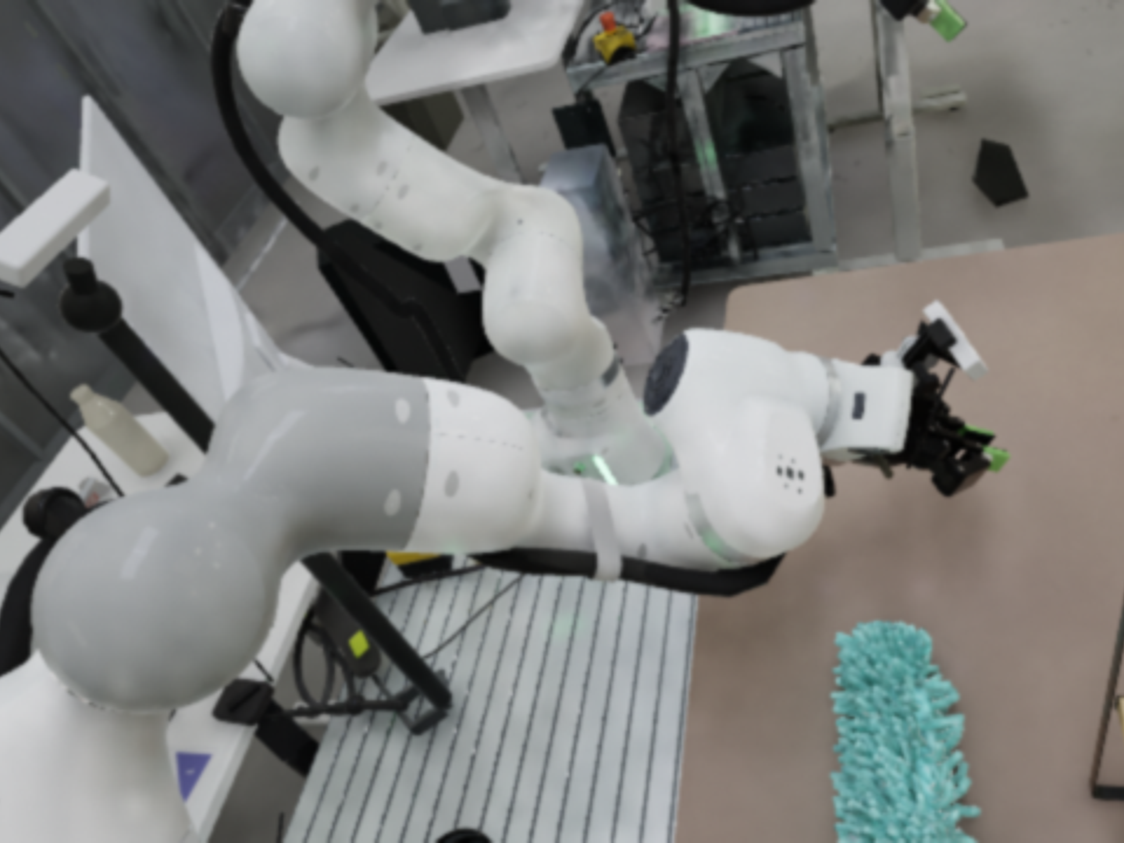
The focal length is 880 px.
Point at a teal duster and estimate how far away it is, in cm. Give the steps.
Location: (902, 804)
Opposite edges: (838, 731), (961, 731)
Apparent size = 961 - 838 = 123 px
Physical size ~ 9.5 cm
Distance from the camera = focal length * physical size / apparent size = 880 * 9.5 / 123 = 68.0 cm
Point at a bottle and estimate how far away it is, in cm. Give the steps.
Location: (118, 422)
Opposite edges: (77, 388), (158, 470)
Apparent size = sqrt((158 - 77)**2 + (470 - 388)**2) = 115 px
Physical size ~ 17.2 cm
Distance from the camera = focal length * physical size / apparent size = 880 * 17.2 / 115 = 131.6 cm
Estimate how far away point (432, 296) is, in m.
2.38
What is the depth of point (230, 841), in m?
1.82
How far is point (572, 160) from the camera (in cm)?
220.8
